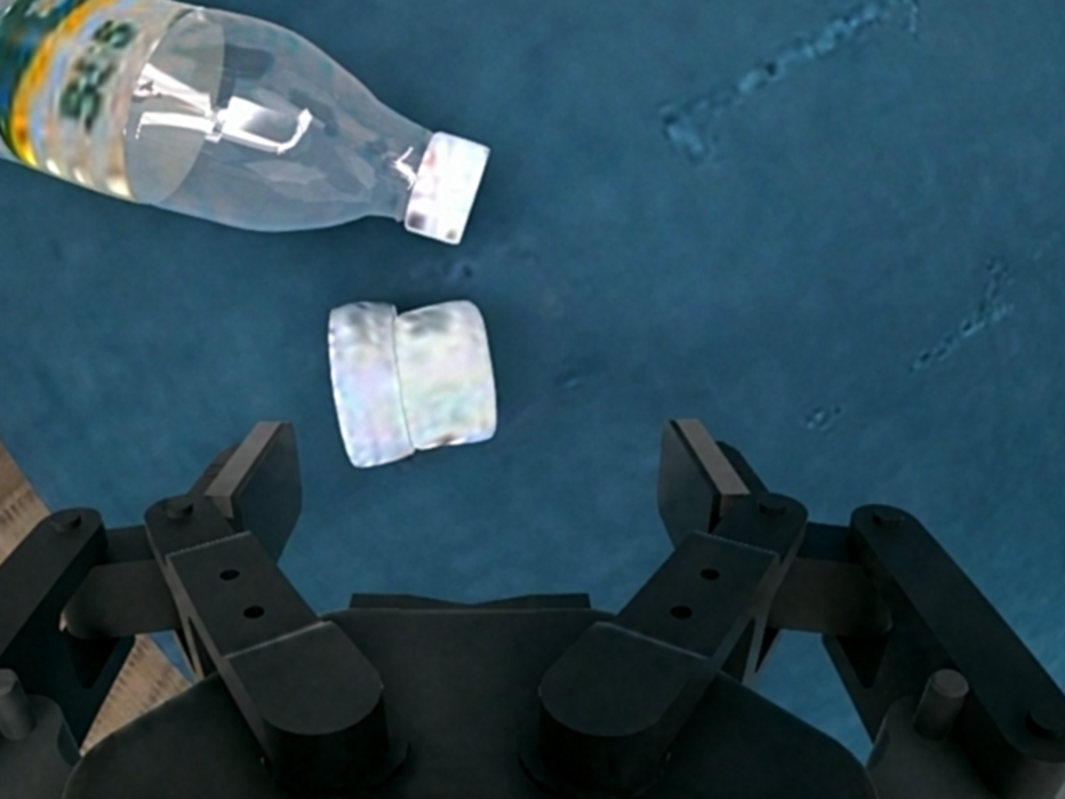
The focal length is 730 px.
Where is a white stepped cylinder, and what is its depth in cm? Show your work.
Pixel: (446, 352)
Opposite edges: (434, 305), (456, 443)
Apparent size = √((456 − 434)² + (443 − 305)²) = 140 px
True size ≈ 4.6 cm
Depth = focal length × true size ÷ apparent size = 730 × 4.6 ÷ 140 = 24.0 cm
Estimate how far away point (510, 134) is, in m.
0.244
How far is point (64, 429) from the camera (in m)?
0.284
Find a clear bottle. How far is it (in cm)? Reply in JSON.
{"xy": [166, 89], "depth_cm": 17.6}
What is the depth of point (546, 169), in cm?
24.8
